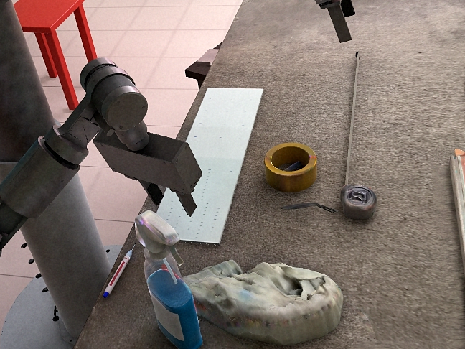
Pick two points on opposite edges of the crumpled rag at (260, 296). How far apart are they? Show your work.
Actual span ≈ 12.7 cm
Edge pixels: (252, 339), (268, 263)
Apparent span = √((268 − 252)² + (339 − 263)²) = 78 px
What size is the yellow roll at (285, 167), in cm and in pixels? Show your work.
Actual span ≈ 10.1 cm
Edge pixels: (264, 168), (316, 166)
Apparent span = √((316 − 264)² + (168 − 166)²) = 52 px
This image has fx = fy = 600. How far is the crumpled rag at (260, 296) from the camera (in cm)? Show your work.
Depth = focal length × actual span ÷ apparent span = 600 × 12.7 ÷ 78 = 97.7 cm
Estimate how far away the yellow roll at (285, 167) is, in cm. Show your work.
Depth = focal length × actual span ÷ apparent span = 600 × 10.1 ÷ 52 = 116.5 cm
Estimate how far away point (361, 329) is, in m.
0.93
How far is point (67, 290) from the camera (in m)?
1.40
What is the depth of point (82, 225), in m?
1.32
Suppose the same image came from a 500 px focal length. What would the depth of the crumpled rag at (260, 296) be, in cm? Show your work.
Depth = focal length × actual span ÷ apparent span = 500 × 12.7 ÷ 78 = 81.4 cm
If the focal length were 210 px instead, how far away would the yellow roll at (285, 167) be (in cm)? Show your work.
Depth = focal length × actual span ÷ apparent span = 210 × 10.1 ÷ 52 = 40.8 cm
